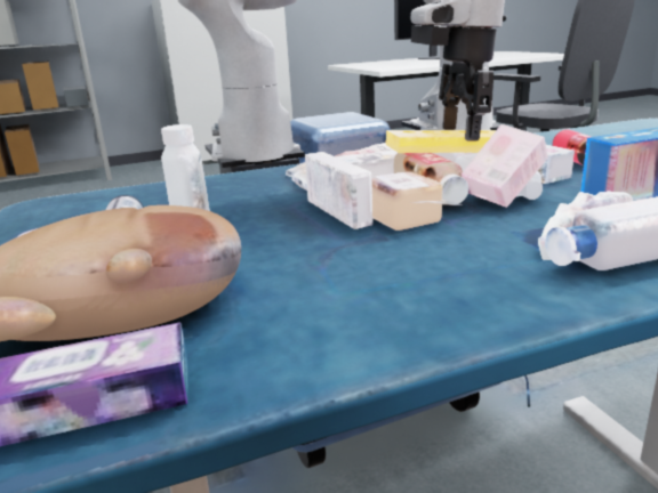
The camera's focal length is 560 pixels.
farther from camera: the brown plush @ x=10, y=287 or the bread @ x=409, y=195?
the bread
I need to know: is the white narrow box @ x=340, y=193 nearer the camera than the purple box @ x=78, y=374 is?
no
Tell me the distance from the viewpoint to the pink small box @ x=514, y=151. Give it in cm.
about 76.6cm
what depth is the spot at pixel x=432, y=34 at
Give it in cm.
about 78.0cm
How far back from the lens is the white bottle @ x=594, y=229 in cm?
about 56.5cm
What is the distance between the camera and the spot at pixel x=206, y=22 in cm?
about 103.0cm
